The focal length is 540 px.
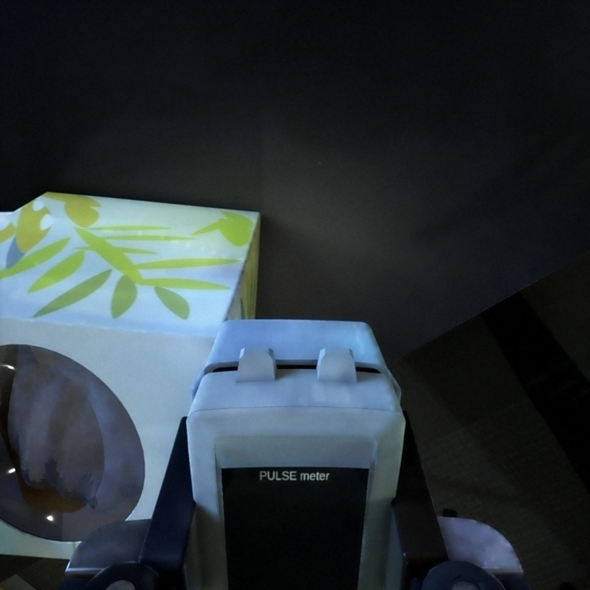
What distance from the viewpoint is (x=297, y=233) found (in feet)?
0.95

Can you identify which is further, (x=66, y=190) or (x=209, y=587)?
(x=66, y=190)

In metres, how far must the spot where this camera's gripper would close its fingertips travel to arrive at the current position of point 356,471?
0.04

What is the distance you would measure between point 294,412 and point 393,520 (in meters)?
0.03

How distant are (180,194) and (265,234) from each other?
49 mm

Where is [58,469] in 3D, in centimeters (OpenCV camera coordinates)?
(-9.3, 6.9, 21.3)

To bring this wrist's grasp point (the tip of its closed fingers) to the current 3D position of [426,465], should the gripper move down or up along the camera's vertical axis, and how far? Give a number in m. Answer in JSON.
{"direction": "down", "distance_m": 0.377}

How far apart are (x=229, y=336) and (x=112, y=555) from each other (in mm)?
43

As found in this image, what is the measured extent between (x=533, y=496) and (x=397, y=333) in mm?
1238

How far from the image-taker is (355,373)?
0.09 meters

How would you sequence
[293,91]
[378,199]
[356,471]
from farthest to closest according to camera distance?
[378,199] > [293,91] > [356,471]

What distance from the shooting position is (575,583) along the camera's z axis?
4.797 ft

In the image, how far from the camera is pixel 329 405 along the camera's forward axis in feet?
0.28

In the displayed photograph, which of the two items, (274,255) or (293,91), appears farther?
(274,255)

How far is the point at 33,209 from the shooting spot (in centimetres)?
25.8

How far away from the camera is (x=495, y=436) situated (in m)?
1.25

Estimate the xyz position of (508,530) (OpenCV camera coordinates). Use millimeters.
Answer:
(545, 603, 1385)

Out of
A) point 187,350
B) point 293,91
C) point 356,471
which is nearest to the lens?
point 356,471

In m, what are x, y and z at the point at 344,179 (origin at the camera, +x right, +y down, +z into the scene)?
(0.025, -0.059, 0.277)

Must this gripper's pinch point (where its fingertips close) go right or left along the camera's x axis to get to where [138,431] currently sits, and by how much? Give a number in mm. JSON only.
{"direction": "left", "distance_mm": 54}

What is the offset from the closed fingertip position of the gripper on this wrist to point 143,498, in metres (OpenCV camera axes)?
(-0.056, 0.042, 0.080)

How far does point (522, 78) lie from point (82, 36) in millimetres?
207

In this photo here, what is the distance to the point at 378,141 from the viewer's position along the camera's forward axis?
0.27 meters

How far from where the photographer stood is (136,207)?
0.28 meters

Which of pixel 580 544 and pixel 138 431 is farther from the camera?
pixel 580 544

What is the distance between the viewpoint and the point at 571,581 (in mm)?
1460

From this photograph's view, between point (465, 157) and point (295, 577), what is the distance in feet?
0.74
